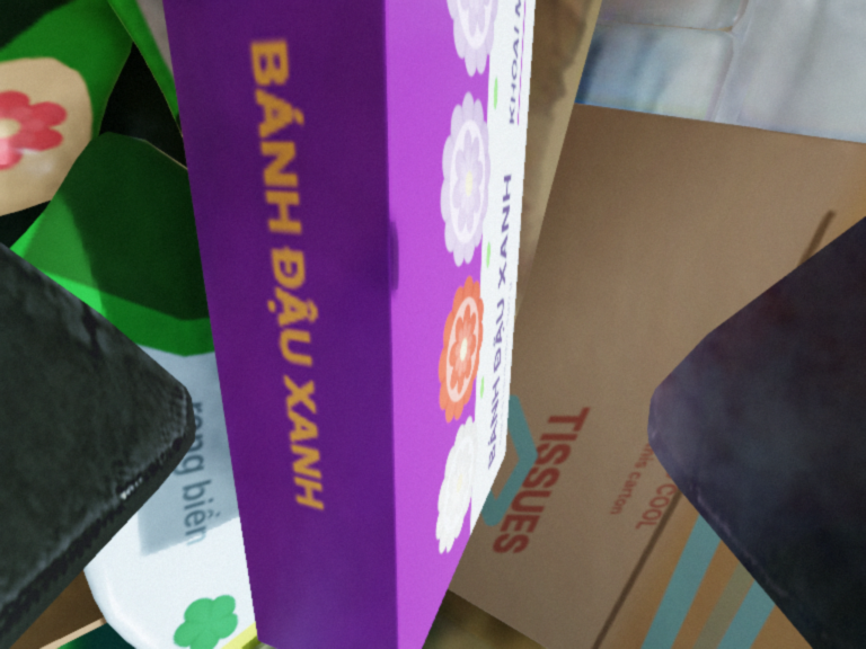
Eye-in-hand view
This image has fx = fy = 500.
Prompt: To center the gripper on pixel 338,167, go left or right?
Response: left

Prompt: How far does the arm still need to advance before the fingertips are even with pixel 205,643 in centimeters? Leave out the unit.
Response: 8.2

Prompt: What lateral and vertical jog brings the TCP onto the line toward pixel 205,643 in centimeters? Leave out the unit. Count right and up as positive.
Response: -9.5, -15.8

